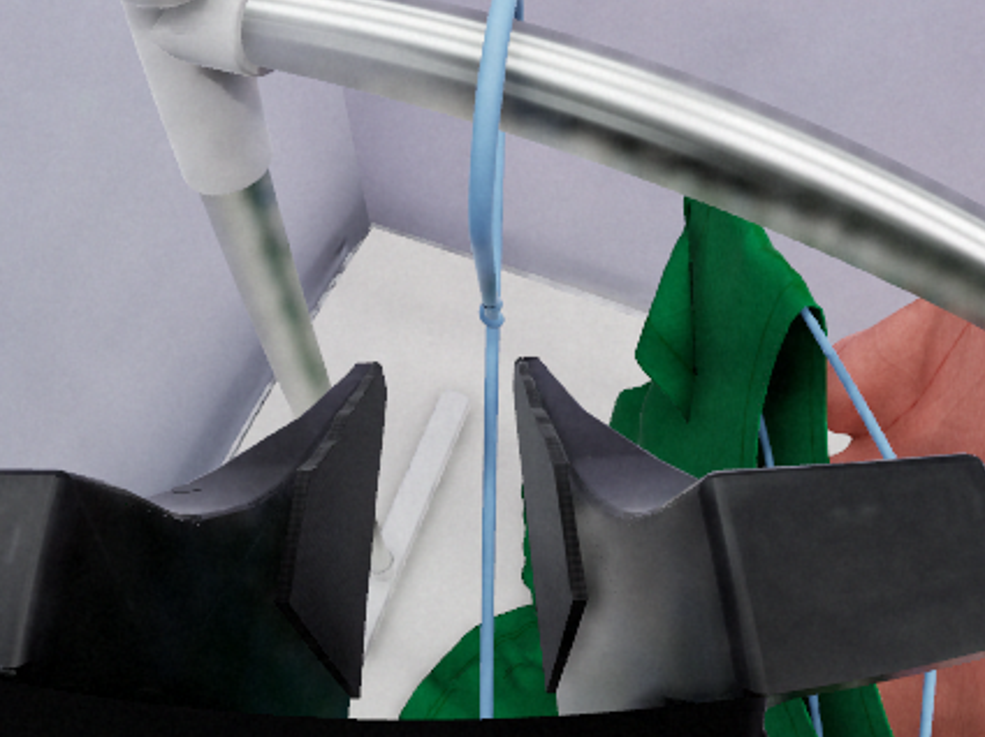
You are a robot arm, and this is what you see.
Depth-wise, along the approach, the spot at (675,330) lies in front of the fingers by 12.6 centimetres.
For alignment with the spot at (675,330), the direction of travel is right.
